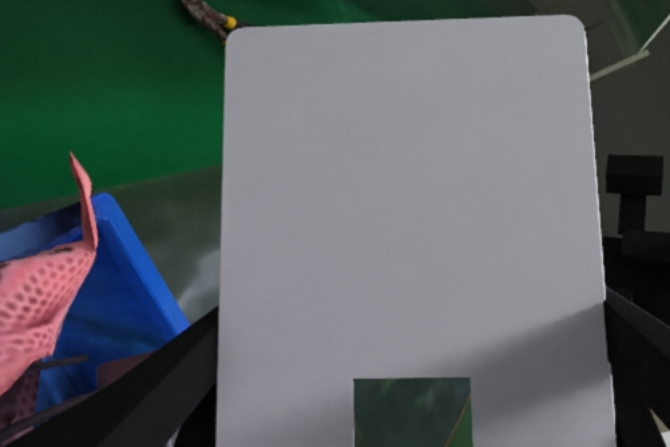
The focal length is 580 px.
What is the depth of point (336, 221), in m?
0.103
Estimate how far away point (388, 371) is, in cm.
9.9
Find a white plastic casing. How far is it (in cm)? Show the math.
Position in the image: (381, 198)
Opposite edges: (220, 230), (600, 230)
Apparent size = 600 - 220 = 380 px
Real size ≈ 6.7 cm
Distance = focal length * real size / apparent size = 580 * 6.7 / 380 = 10.2 cm
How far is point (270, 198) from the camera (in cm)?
10.5
